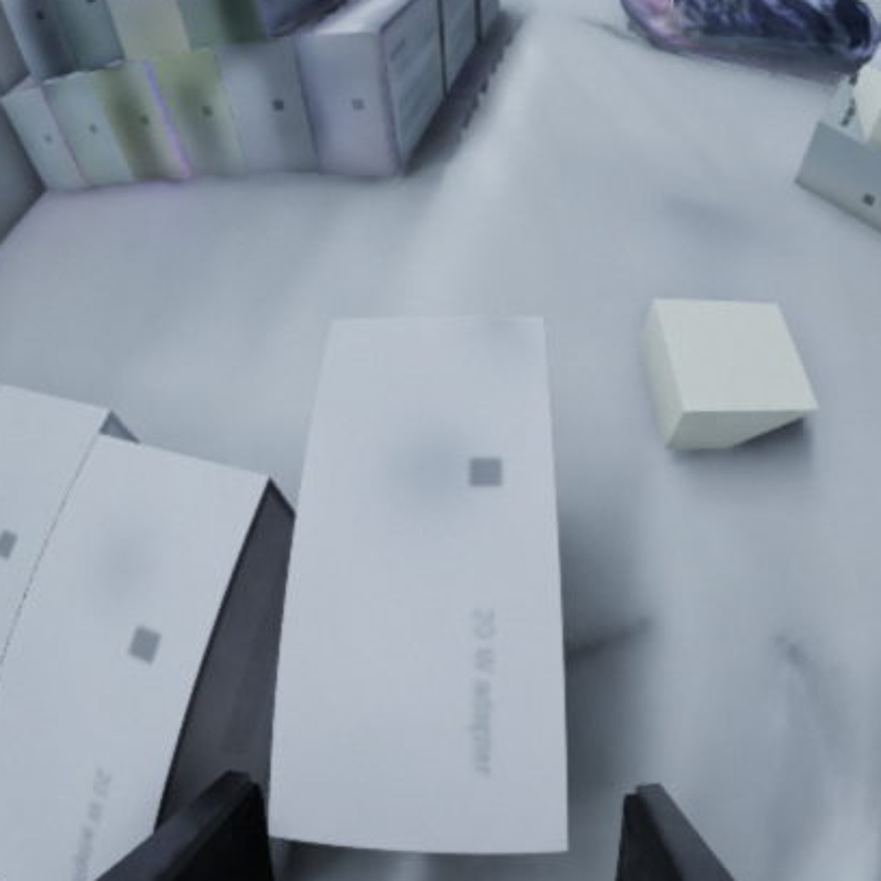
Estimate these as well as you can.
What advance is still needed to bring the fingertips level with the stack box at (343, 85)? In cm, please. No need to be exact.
About 13 cm along the axis.

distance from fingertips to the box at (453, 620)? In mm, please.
Roughly 40 mm.

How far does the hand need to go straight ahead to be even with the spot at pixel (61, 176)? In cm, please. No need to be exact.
Approx. 18 cm.

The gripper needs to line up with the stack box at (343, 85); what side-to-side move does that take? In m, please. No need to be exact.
Maybe 0.06 m to the left.

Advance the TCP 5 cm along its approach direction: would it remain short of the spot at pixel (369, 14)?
Yes

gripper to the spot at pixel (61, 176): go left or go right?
Hmm, left.

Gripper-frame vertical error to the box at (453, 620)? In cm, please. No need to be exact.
Shift 4 cm up.

